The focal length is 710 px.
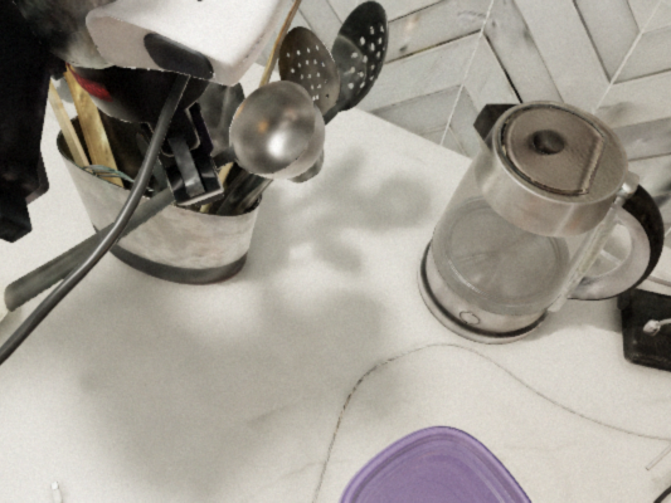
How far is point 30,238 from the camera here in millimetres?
787

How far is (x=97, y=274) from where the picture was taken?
30.39 inches

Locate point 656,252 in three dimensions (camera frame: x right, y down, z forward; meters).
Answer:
(0.295, 0.001, 0.649)

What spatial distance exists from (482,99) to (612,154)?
24.6 centimetres

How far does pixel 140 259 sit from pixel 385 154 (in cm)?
34.6

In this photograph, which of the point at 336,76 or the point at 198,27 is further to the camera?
the point at 336,76

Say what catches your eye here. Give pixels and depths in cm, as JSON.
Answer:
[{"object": "black skimmer spoon", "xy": [378, 18], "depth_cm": 59.4}, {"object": "glass electric kettle", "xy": [529, 193], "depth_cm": 59.8}, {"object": "metal utensil", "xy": [265, 184], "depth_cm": 65.4}, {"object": "metal serving ladle", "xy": [268, 149], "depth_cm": 52.2}, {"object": "metal skimmer", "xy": [286, 63], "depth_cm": 63.2}]

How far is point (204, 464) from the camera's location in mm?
674

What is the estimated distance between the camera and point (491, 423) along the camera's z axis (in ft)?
2.40

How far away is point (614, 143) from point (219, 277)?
0.42 m

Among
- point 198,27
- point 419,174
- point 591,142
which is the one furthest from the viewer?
point 419,174

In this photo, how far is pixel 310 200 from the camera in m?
0.86

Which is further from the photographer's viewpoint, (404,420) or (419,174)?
(419,174)

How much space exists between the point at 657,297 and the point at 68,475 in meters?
0.65

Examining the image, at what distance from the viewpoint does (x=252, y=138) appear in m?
0.52

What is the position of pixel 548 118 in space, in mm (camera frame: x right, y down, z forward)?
(194, -121, 645)

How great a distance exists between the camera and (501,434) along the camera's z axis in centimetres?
72.5

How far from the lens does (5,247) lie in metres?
0.78
